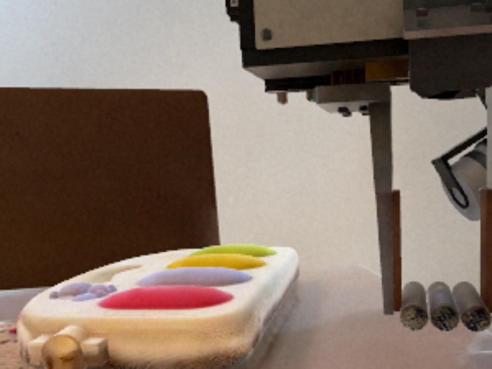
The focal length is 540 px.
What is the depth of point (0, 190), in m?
0.691
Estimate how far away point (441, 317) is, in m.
0.191
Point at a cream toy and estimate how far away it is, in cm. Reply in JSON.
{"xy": [213, 333], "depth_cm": 29.0}
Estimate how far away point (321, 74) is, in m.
0.215
